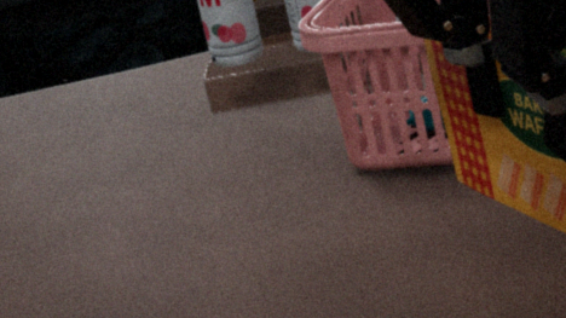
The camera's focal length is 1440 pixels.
the pink basket at column 322, row 22 camera depth (m):
1.35
pixel column 562, row 293 observed depth (m):
1.07
camera-to-pixel column 473, row 259 distance (m):
1.15
camera range to pixel column 510, row 298 (m):
1.08
which nearer pixel column 264, row 149 vs pixel column 243, row 250:
pixel column 243, row 250
camera depth of pixel column 238, row 233 (m):
1.30
distance the pink basket at column 322, row 22 to pixel column 473, row 259 (m):
0.31
pixel column 264, row 149 / pixel column 510, row 298 distance (m):
0.47
